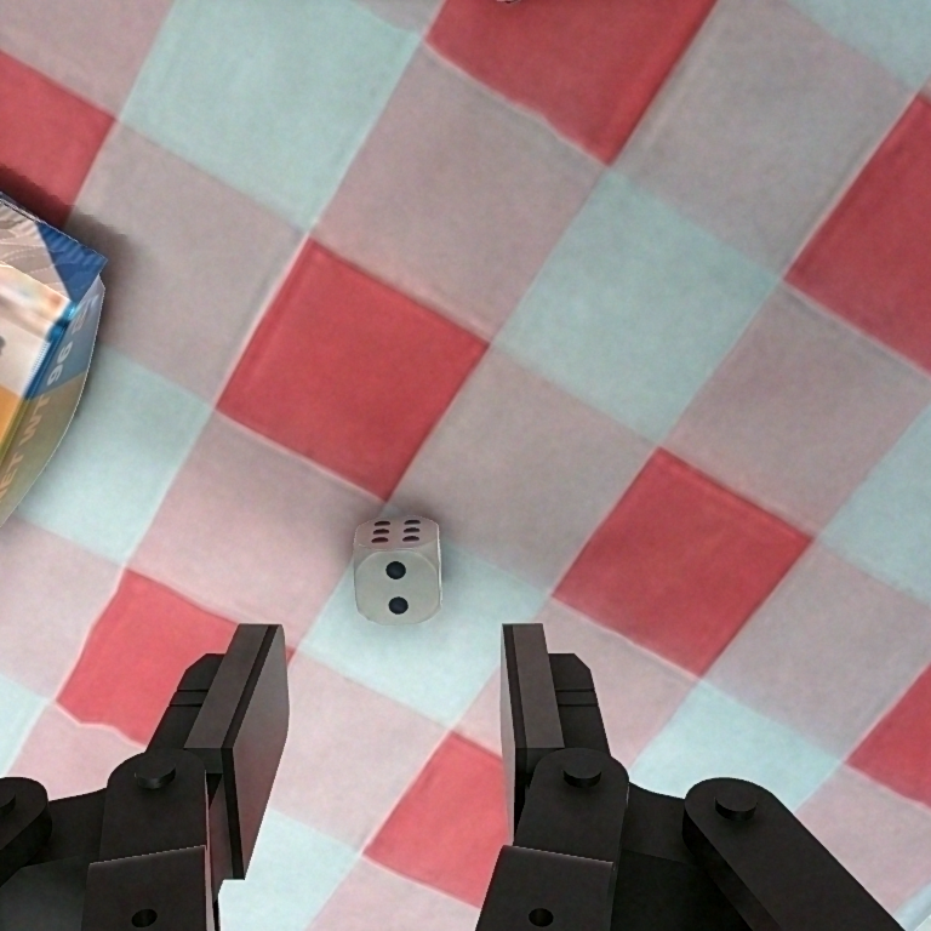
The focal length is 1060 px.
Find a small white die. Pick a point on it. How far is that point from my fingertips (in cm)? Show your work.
Where the fingertips would meet: at (391, 690), depth ≈ 17.5 cm
Small white die: at (380, 581), depth ≈ 21.0 cm
Ahead = object depth − fingertip depth = 21.0 − 17.5 = 3.5 cm
Right of the fingertips ≈ -0.5 cm
Down from the fingertips ≈ -1.4 cm
Distance = √(ahead² + right² + down²) = √(3.5² + (-0.5)² + (-1.4)²) = 3.8 cm
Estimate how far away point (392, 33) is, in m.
0.191
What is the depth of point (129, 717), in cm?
24.1
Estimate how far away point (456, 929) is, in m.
0.262
